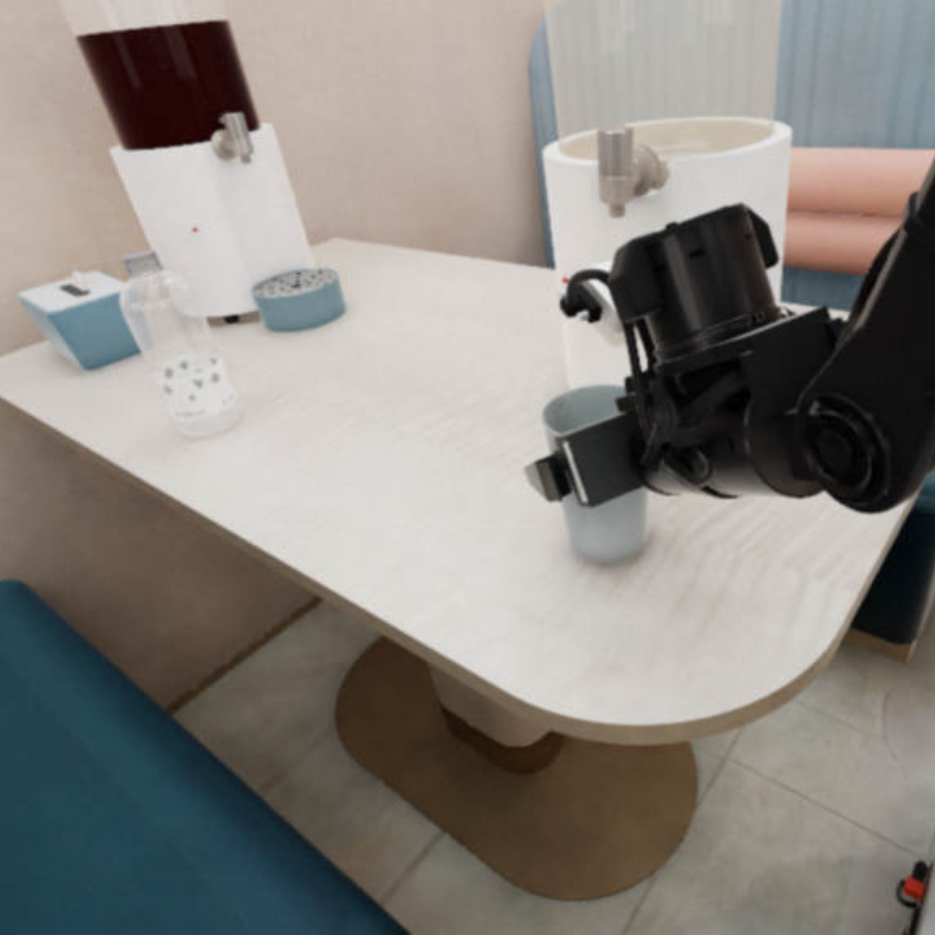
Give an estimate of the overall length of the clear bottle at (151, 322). 16.3 centimetres
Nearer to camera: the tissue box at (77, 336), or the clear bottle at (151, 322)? the clear bottle
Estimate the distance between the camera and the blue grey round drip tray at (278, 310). 93.9 centimetres
